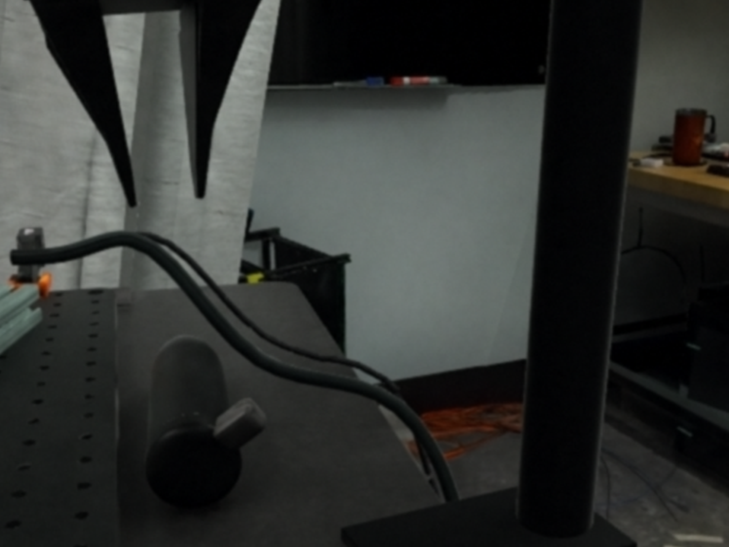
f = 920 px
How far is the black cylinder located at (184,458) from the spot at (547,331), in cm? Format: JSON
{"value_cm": 16.2}
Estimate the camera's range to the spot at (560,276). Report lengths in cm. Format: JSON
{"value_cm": 33.8}
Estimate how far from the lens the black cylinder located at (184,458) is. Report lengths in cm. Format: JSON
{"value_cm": 38.9}
